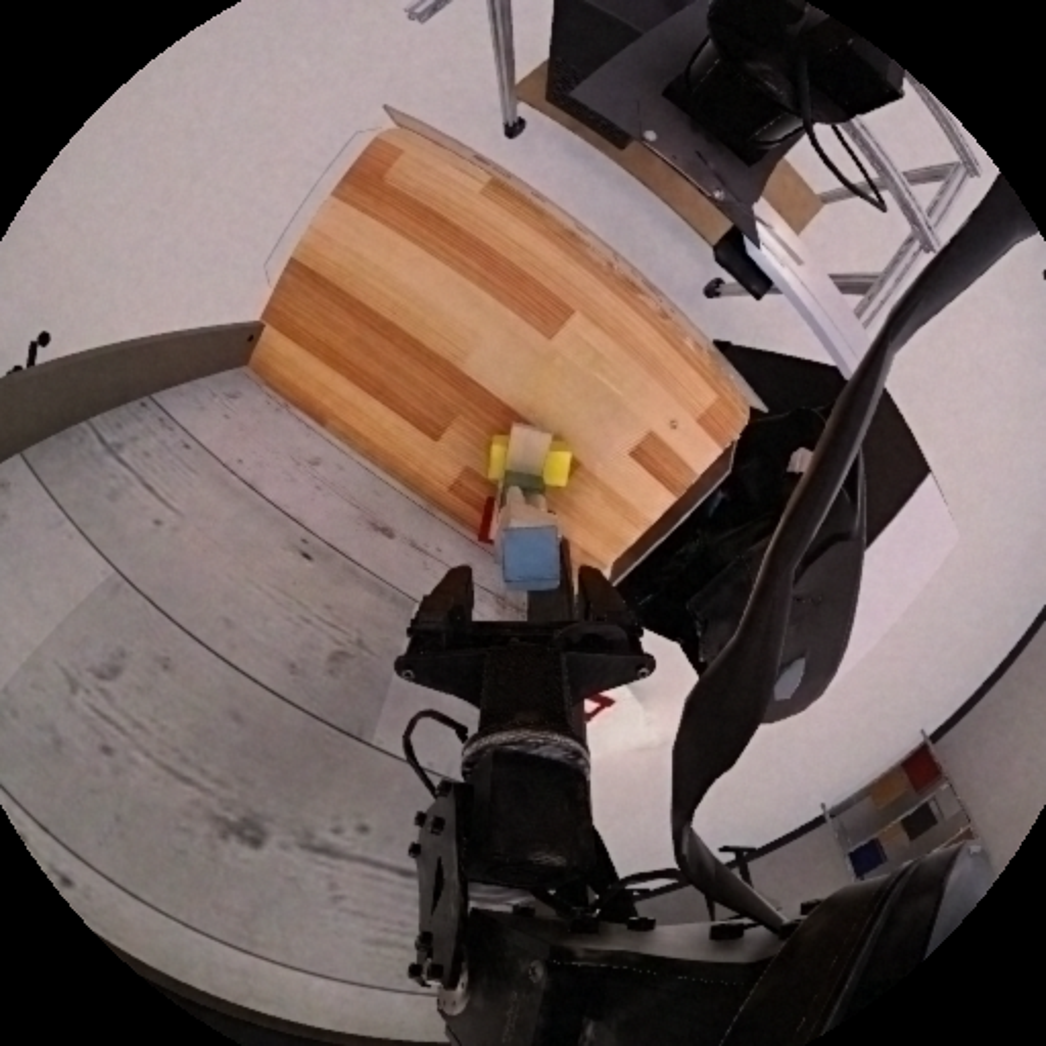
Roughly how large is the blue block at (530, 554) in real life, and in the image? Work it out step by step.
Real size ≈ 3.4 cm
Endpoints: (529, 527), (532, 590)
Size in pixels = √((532 − 529)² + (590 − 527)²) = 63 px
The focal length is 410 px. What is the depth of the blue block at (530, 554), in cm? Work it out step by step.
Depth = focal length × real size ÷ size in pixels = 410 × 3.4 ÷ 63 = 22.1 cm
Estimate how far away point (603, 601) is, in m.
0.170
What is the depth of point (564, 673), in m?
0.134
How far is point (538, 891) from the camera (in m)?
0.077
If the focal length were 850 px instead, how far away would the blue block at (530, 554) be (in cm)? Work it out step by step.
Depth = focal length × real size ÷ size in pixels = 850 × 3.4 ÷ 63 = 45.9 cm
